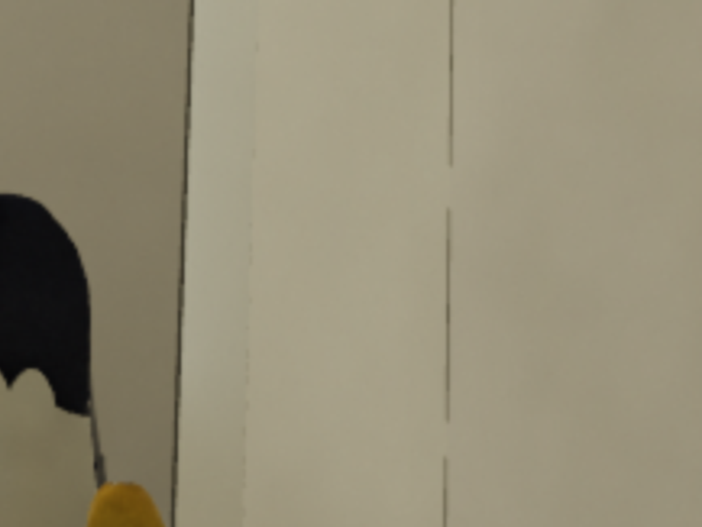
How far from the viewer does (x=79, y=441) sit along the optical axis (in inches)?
26.84

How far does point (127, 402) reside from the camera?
70.73 inches

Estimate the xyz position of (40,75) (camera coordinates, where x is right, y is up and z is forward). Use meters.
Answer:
(-0.338, 0.204, 1.797)

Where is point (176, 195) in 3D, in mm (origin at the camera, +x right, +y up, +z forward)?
(-191, 74, 1827)

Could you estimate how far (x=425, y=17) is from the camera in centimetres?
110.4

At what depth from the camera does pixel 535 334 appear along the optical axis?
0.94m

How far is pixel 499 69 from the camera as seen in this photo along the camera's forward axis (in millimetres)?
993

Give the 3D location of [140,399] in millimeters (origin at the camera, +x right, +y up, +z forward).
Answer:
(-226, -147, 1801)

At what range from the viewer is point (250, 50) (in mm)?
1487

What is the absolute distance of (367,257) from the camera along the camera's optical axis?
1.18 metres

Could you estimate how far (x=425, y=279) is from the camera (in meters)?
1.08

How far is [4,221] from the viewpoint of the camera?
2.175 ft
